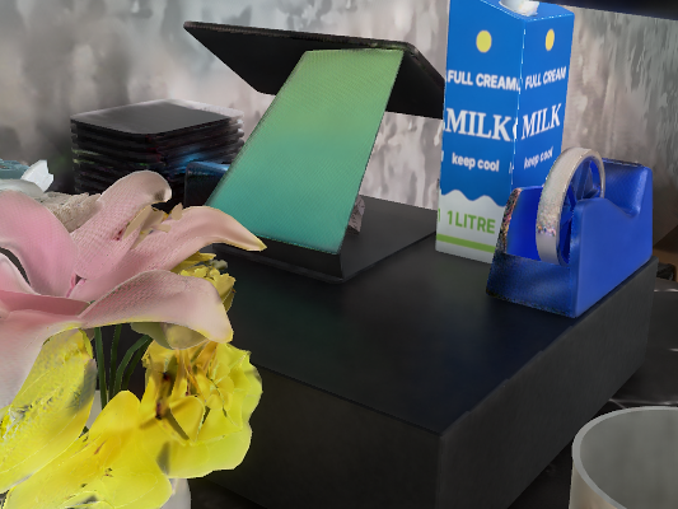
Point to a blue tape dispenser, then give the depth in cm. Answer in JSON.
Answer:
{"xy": [597, 246], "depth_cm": 64.5}

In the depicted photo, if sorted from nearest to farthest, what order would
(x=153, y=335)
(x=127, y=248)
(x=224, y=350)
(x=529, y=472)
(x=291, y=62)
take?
(x=153, y=335)
(x=127, y=248)
(x=224, y=350)
(x=529, y=472)
(x=291, y=62)

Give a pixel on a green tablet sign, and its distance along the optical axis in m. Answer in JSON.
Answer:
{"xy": [322, 126], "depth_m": 0.728}

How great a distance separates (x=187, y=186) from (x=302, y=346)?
0.567 m

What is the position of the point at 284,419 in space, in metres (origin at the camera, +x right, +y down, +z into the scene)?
(-0.032, 0.096, 0.550)

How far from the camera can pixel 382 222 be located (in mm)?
816

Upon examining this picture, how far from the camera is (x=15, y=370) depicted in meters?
0.374

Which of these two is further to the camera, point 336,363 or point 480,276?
point 480,276

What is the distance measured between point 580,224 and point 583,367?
0.340 feet

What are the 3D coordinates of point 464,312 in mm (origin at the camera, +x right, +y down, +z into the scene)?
(85, 39, 637)

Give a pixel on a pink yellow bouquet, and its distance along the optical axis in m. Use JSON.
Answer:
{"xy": [52, 416], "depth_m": 0.412}

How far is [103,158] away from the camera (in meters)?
1.139

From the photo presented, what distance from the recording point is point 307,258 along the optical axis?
0.695 m

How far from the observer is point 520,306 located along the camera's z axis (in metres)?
0.650

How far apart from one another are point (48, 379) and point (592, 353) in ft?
1.296

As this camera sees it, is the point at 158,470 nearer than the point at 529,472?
Yes

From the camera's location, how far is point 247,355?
1.721 ft

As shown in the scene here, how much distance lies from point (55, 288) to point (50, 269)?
1.0cm

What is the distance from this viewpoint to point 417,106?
0.806 m

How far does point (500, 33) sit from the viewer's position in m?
0.674
